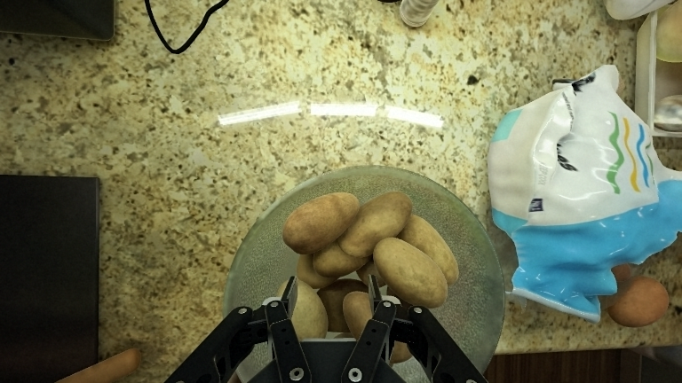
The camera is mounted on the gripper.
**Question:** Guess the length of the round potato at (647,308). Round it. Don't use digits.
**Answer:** eight centimetres

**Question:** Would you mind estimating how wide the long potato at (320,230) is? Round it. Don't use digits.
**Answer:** five centimetres

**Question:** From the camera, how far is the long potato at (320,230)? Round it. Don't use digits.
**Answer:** twenty-one centimetres

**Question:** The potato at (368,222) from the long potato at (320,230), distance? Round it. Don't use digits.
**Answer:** five centimetres

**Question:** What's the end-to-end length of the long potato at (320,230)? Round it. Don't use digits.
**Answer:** nine centimetres

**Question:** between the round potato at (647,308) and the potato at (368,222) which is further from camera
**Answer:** the round potato

